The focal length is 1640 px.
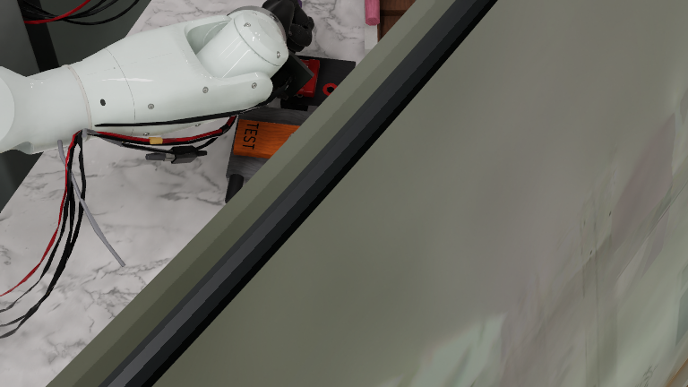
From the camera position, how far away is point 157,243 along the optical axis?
2.015 m

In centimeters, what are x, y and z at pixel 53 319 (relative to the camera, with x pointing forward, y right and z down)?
(196.6, -34.8, 15.1)

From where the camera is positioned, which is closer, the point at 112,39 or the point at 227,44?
the point at 227,44

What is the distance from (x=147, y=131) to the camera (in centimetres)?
175.4

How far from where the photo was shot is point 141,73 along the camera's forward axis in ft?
5.670

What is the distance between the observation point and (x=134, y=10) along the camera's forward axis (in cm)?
311.1

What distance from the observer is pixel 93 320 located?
1964 mm

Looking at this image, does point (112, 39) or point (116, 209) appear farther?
point (112, 39)

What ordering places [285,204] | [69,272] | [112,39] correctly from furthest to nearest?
[112,39]
[69,272]
[285,204]

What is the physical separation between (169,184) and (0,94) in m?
0.435

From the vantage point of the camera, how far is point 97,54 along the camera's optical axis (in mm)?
1745

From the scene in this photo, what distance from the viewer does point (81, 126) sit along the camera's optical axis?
1708 millimetres

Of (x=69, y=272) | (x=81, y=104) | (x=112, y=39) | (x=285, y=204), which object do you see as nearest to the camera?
(x=285, y=204)

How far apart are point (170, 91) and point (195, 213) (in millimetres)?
333

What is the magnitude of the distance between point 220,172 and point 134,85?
14.18 inches

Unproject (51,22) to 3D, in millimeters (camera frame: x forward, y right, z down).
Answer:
(3100, -553, -322)

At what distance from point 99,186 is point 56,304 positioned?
0.168 metres

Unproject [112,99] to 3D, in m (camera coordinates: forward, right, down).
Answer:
(1.713, -0.242, -0.098)

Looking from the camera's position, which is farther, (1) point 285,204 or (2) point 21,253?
(2) point 21,253

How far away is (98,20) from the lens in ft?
10.174

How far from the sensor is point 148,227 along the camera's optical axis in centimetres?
202.6

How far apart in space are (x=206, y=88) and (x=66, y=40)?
1.394m

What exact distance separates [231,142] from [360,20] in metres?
0.251
